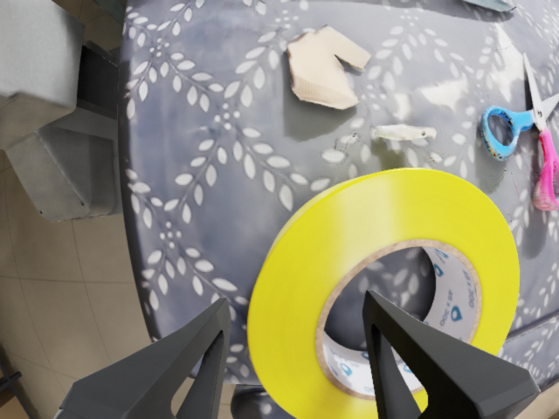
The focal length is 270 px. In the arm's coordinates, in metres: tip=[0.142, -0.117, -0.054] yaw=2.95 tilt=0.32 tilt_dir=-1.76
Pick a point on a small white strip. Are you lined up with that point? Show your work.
Small white strip: pixel (399, 135)
Spot straight below the gripper: (295, 280)
Error right in the picture ≈ 0.058 m
Error up in the picture ≈ 0.076 m
Picture right, in the arm's axes = (cos(yaw), sin(yaw)) = (cos(2.95), sin(2.95)) = (-0.982, 0.190)
Picture up, in the arm's axes = (-sin(yaw), cos(yaw)) = (-0.190, -0.982)
Move = error right · picture right + error up · picture up = 0.058 · (-0.982, 0.190) + 0.076 · (-0.190, -0.982) = (-0.071, -0.064) m
New position = tip + move = (0.142, -0.117) + (-0.071, -0.064) = (0.071, -0.181) m
Length of the move = √((-0.071)² + (-0.064)²) = 0.096 m
Lined up (within 0.02 m)? 0.096 ≥ 0.02, so no
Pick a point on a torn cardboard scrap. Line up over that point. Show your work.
Torn cardboard scrap: pixel (313, 78)
Spot straight below the gripper: (295, 280)
Error right in the picture ≈ 0.013 m
Error up in the picture ≈ 0.112 m
Picture right, in the arm's axes = (cos(yaw), sin(yaw)) = (cos(2.95), sin(2.95)) = (-0.982, 0.190)
Picture up, in the arm's axes = (-sin(yaw), cos(yaw)) = (-0.190, -0.982)
Move = error right · picture right + error up · picture up = 0.013 · (-0.982, 0.190) + 0.112 · (-0.190, -0.982) = (-0.034, -0.108) m
New position = tip + move = (0.142, -0.117) + (-0.034, -0.108) = (0.108, -0.225) m
Length of the move = √((-0.034)² + (-0.108)²) = 0.113 m
Lined up already (within 0.02 m)? 0.113 ≥ 0.02, so no
